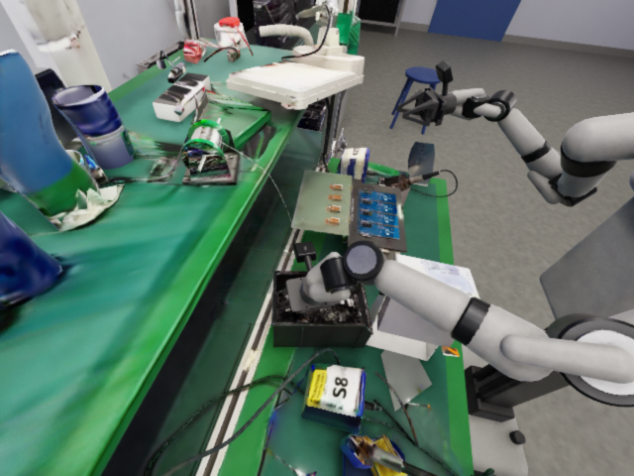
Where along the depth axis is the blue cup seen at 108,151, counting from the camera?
Approximately 0.464 m.
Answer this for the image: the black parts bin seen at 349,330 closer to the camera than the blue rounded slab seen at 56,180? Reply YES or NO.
NO.
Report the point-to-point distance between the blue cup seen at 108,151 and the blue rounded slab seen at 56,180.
Approximately 0.130 m.
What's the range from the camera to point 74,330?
Approximately 0.304 m.
